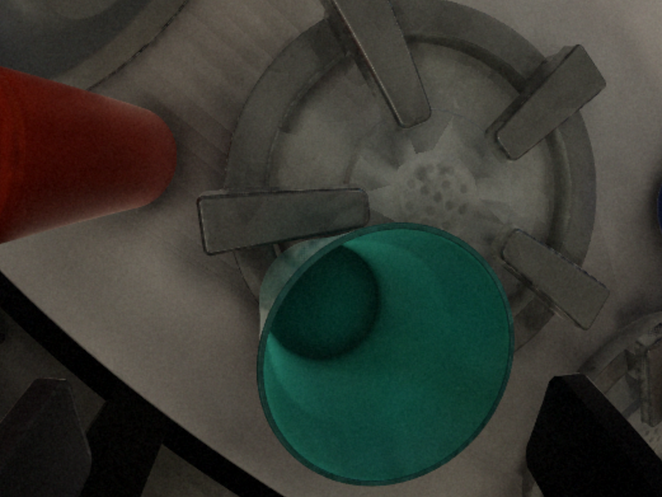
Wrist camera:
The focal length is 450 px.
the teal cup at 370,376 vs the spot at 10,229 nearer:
The spot at 10,229
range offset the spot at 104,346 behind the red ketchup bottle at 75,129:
7.6 cm
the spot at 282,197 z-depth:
12.1 cm
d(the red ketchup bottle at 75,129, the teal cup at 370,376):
9.5 cm
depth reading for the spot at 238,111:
13.9 cm
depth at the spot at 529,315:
15.0 cm
